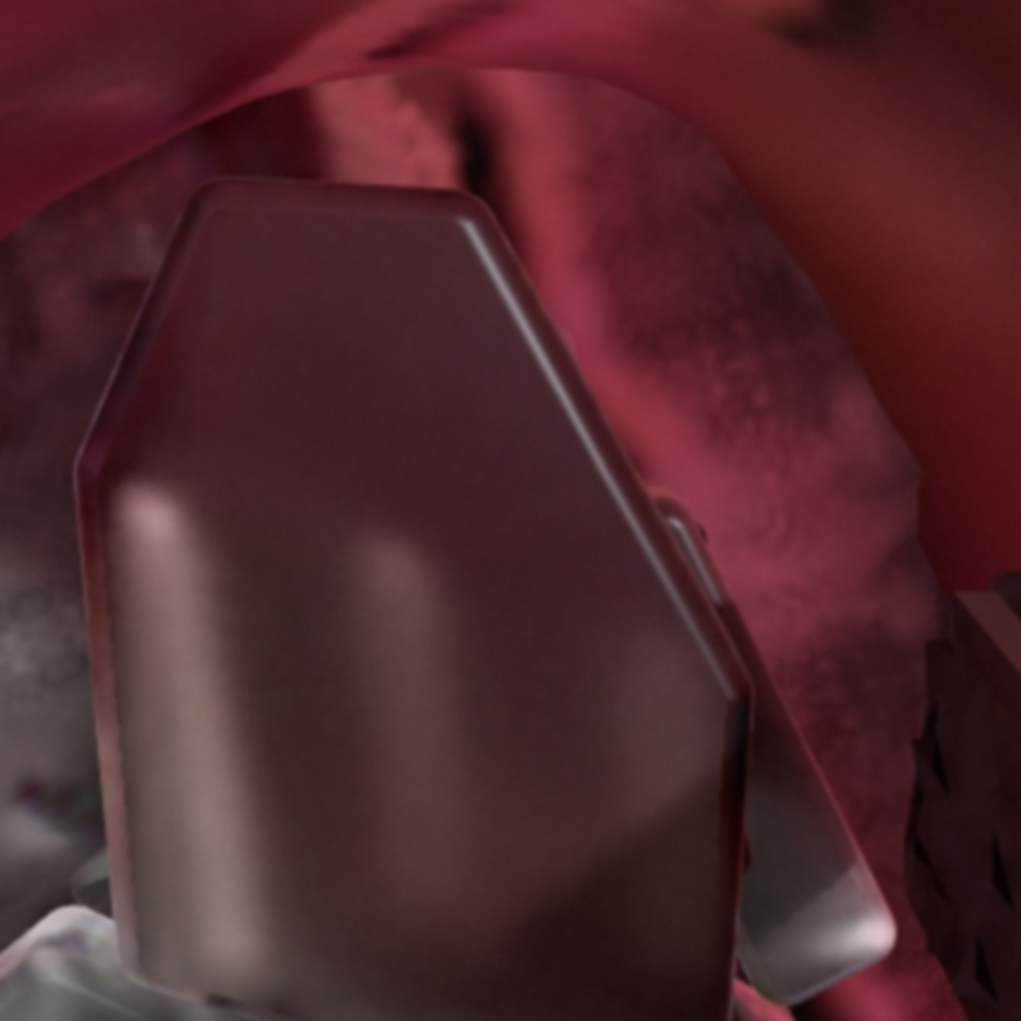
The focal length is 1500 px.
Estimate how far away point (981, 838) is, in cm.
6.5
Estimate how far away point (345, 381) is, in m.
0.068
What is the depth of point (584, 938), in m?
0.075
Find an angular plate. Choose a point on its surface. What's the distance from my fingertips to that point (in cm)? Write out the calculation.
Where the fingertips would meet: at (436, 740), depth ≈ 7.4 cm
Angular plate: at (316, 704), depth ≈ 7.2 cm
Forward = object depth − fingertip depth = 7.2 − 7.4 = -0.2 cm
Right of the fingertips ≈ -0.6 cm
Down from the fingertips ≈ -0.2 cm
Distance = √(forward² + right² + down²) = √((-0.2)² + (-0.6)² + (-0.2)²) = 0.7 cm
